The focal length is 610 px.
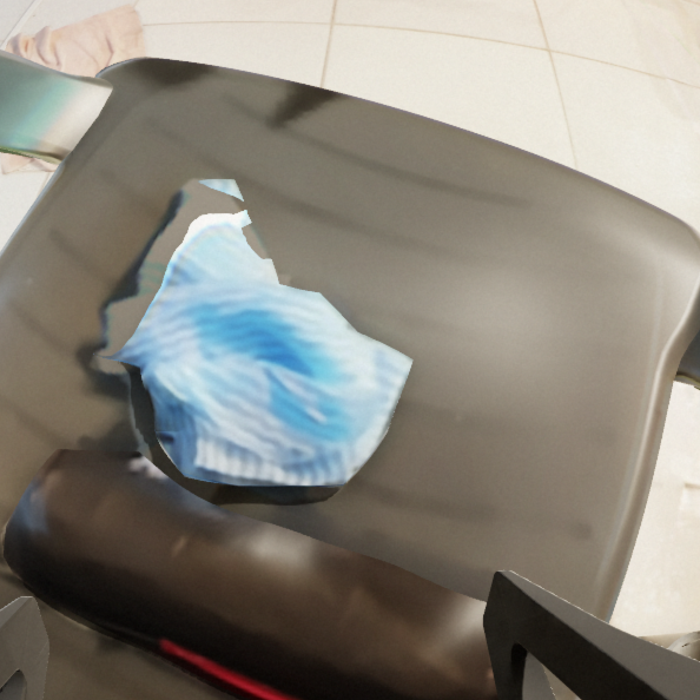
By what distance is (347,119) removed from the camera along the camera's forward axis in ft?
1.17

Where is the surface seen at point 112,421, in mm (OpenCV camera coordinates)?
(-119, 34, 290)

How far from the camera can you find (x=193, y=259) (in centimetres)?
29.5

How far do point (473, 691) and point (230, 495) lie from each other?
5.70 inches

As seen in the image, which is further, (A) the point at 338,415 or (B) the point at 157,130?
(B) the point at 157,130

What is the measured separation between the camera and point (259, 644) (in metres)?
0.23

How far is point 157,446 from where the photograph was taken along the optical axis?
0.950 ft

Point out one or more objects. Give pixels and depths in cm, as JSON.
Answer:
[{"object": "dark brown cylinder", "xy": [431, 672], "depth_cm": 21.9}, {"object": "blue striped cloth", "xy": [295, 395], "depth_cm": 26.5}]

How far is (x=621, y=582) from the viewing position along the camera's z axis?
258 mm

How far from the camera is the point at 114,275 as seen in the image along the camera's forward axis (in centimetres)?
29.6

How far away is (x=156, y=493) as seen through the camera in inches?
10.08

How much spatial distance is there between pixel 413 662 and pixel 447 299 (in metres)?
0.18

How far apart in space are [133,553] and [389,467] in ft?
0.41

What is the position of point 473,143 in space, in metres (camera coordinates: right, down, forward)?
(0.075, -0.124, 0.352)

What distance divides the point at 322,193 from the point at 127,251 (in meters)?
0.11

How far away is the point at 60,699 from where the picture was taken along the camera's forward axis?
0.673 feet

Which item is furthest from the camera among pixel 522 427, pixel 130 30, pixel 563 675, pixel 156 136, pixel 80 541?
pixel 130 30

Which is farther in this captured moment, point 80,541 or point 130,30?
point 130,30
